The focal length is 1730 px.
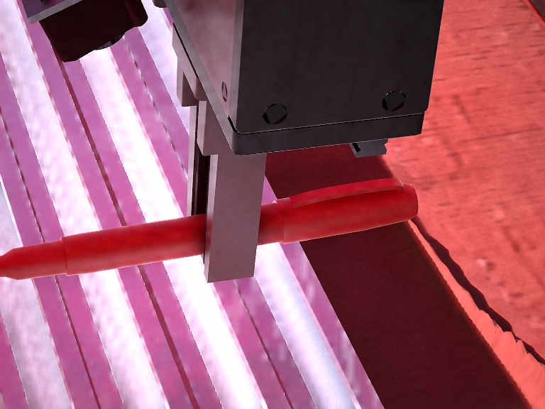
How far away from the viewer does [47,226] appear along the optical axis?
0.539m

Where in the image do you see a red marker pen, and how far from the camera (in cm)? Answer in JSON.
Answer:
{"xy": [160, 245], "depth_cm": 47.4}

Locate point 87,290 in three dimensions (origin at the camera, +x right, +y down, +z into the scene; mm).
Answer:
(-57, 27, 536)

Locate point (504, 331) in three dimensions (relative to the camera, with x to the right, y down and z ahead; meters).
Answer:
(0.077, 0.042, 0.574)

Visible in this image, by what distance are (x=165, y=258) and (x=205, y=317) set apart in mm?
56

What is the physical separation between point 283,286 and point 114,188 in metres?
0.064

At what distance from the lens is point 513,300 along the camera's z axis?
0.601 meters

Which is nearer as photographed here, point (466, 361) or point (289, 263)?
point (289, 263)

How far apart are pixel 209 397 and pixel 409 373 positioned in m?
0.106

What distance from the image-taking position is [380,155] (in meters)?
0.663

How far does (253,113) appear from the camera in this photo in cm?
36.4

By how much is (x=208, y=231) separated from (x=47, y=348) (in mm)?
76

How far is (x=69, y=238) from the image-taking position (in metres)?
0.471

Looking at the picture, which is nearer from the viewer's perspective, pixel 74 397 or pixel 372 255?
pixel 74 397

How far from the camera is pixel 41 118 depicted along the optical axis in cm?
60.5

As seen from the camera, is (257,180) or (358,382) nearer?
(257,180)

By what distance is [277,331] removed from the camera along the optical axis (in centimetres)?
50.6

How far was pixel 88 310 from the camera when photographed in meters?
0.509
